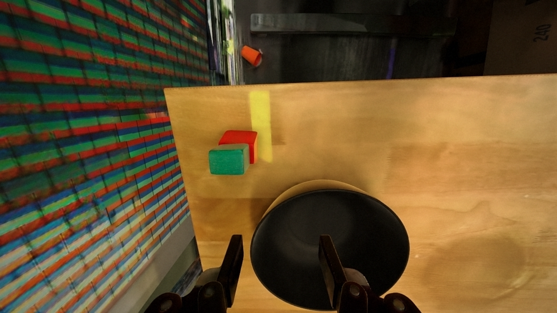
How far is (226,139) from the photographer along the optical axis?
0.205 metres

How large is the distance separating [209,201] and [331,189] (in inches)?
7.03

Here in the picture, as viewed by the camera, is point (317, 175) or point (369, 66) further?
point (369, 66)

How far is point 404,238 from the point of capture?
0.626ft

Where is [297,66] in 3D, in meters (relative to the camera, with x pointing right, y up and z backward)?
(0.092, 0.430, -0.864)

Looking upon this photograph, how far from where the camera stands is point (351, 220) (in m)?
0.255

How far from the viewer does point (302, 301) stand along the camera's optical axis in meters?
0.230

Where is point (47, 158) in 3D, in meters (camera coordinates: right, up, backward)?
(-0.346, -0.004, -0.272)

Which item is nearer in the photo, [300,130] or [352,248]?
[300,130]

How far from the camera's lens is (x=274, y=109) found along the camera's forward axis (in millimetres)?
218

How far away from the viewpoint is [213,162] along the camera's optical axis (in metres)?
0.170

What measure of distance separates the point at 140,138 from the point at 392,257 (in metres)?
0.539

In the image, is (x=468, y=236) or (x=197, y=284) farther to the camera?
(x=468, y=236)

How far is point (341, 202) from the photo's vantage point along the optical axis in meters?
0.247

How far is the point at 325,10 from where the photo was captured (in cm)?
78.9

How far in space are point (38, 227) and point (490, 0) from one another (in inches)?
52.64

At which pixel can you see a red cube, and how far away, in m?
(227,135), 0.213 m

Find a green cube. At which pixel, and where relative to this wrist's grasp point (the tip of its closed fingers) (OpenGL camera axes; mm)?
(219, 157), offset (-56, 65, -28)

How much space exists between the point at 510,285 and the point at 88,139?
741 mm
